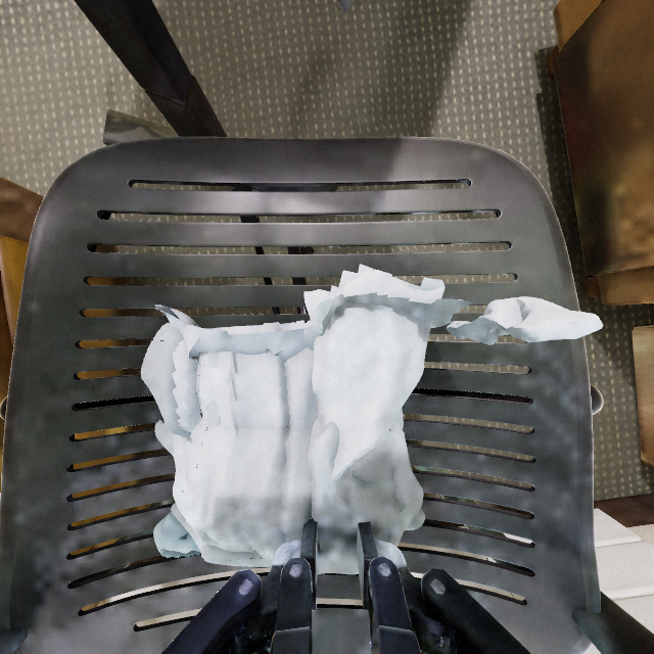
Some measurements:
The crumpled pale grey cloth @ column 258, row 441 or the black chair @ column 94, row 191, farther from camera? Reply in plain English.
The black chair is farther.
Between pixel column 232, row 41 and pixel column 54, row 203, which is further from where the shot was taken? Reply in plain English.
The more distant is pixel column 232, row 41.
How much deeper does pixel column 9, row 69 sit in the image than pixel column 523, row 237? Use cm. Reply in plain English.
About 45.5 centimeters.
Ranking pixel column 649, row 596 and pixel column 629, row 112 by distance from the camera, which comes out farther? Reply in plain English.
It's pixel column 629, row 112.
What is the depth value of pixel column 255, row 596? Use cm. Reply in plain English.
Roughly 8.0 centimeters.
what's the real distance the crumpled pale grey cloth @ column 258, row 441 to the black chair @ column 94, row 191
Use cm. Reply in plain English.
Around 22.6 centimeters.
